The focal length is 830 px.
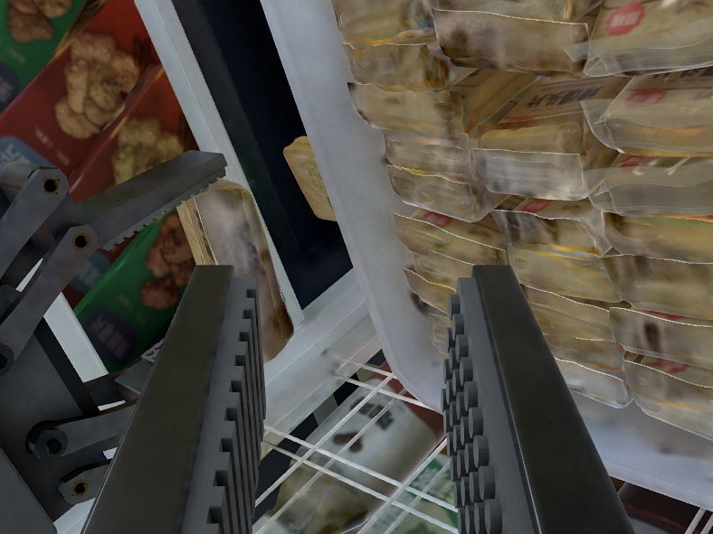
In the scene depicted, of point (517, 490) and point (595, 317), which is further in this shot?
point (595, 317)

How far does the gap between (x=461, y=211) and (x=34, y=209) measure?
17.6cm

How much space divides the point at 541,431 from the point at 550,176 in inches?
9.49

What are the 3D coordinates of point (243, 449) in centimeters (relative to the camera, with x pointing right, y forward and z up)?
(-1.2, 8.8, -1.9)

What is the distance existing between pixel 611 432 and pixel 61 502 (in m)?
0.24

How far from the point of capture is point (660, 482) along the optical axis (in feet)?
1.15

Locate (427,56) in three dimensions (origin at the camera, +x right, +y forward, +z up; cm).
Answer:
(2.7, 31.4, 8.0)

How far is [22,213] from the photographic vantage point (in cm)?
24.5

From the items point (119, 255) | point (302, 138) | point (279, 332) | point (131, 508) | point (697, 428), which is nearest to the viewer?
point (131, 508)

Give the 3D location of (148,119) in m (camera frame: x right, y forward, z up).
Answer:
(-0.135, 0.536, 0.096)

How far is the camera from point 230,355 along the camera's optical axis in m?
0.09

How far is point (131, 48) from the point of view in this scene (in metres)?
0.54

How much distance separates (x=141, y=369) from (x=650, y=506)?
271 millimetres

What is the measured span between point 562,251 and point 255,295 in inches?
10.01

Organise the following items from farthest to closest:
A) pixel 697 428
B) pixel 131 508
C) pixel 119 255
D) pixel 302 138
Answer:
pixel 119 255 → pixel 302 138 → pixel 697 428 → pixel 131 508

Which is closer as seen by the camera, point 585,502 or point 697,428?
point 585,502

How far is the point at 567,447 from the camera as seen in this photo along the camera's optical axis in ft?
0.25

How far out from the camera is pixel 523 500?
7.3cm

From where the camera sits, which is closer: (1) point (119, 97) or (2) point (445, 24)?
(2) point (445, 24)

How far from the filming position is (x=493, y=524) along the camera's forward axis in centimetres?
7.4

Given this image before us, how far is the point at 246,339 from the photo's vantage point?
93mm

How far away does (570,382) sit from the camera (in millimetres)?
368

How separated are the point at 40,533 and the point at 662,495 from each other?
1.012 ft
